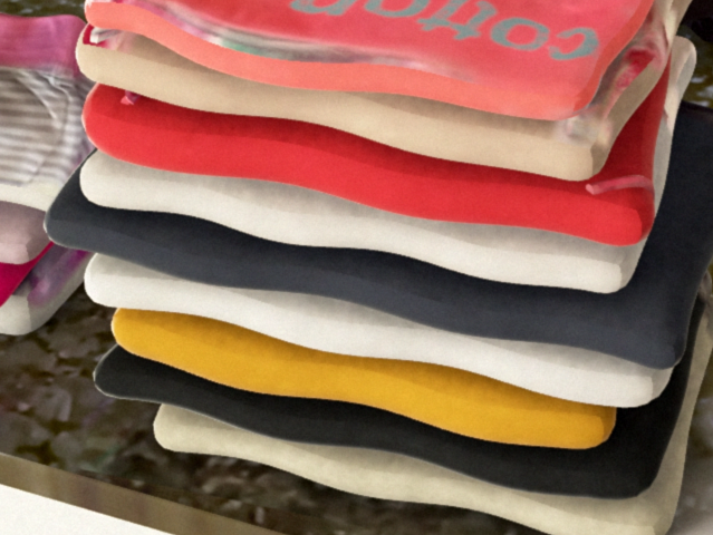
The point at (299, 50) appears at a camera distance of 63.1 cm.
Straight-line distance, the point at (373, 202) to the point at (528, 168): 6.6 cm.
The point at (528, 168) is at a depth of 63.7 cm.
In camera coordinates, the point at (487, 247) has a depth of 66.7 cm.
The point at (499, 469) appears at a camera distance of 72.6 cm.
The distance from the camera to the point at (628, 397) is 68.6 cm.
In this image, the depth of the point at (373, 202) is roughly 66.6 cm.
